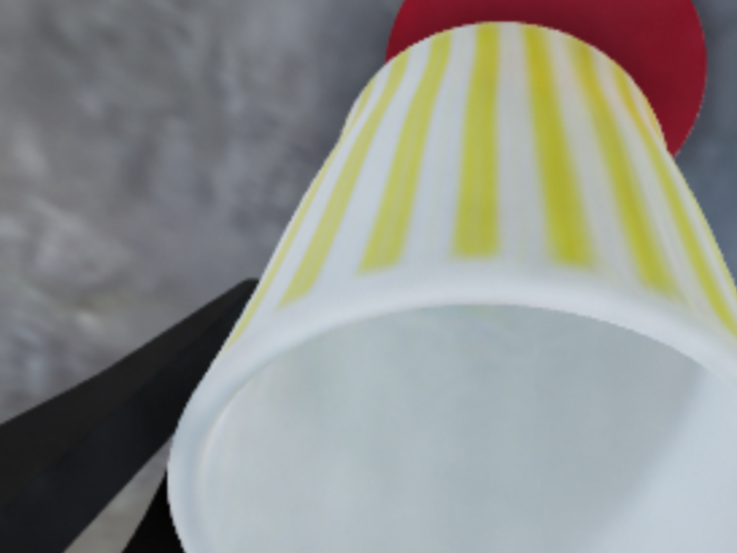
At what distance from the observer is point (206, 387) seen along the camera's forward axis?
8.0 centimetres

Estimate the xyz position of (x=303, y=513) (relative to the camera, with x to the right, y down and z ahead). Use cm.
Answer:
(-0.8, 3.5, 11.6)

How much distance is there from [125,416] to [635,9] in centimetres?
14.0

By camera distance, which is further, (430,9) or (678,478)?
(430,9)

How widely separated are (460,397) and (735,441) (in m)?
0.064

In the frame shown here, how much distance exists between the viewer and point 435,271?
0.066 metres

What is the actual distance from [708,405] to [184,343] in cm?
8.0

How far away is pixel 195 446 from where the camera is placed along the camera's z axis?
8.5 cm

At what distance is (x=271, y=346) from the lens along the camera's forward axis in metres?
0.074

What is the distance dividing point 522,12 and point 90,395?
126 millimetres

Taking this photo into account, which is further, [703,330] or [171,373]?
[171,373]

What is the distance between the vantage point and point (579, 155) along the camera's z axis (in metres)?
0.086

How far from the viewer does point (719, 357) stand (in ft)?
0.211

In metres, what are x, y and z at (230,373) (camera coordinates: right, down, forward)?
(-0.013, 0.009, 0.077)

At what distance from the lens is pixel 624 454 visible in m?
0.123

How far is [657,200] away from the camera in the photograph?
8.4 centimetres

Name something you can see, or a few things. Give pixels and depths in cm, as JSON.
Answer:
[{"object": "yellow striped white mug", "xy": [403, 379], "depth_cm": 14.9}]
